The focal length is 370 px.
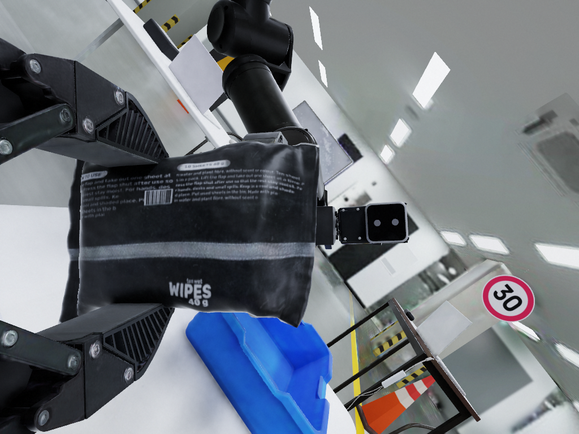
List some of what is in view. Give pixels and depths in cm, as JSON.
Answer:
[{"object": "black package", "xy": [257, 231], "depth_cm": 16.1}, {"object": "white table", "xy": [203, 122], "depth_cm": 186.0}, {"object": "desk", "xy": [463, 403], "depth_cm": 161.6}, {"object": "flat rectangular panel", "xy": [202, 82], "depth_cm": 199.3}]

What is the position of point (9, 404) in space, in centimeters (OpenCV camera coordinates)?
(-7.7, 5.1, 10.3)

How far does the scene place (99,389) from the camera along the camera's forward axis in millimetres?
122

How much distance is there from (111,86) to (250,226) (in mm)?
75

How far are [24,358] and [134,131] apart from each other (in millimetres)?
94

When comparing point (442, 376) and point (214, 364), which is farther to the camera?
point (442, 376)

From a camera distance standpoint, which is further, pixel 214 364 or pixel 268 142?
pixel 214 364

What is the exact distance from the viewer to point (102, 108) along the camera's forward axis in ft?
0.430

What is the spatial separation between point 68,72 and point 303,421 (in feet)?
1.428

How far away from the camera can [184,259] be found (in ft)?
0.535

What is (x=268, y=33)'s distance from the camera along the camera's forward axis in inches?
23.01

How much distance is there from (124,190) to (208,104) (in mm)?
1939

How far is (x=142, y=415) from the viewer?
345 millimetres

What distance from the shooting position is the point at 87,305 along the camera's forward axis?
177 millimetres

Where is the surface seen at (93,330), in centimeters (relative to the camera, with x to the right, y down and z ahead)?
(-6.8, 3.9, 12.9)

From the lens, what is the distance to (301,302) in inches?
6.68

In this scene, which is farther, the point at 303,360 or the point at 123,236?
the point at 303,360

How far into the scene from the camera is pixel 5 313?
0.294m
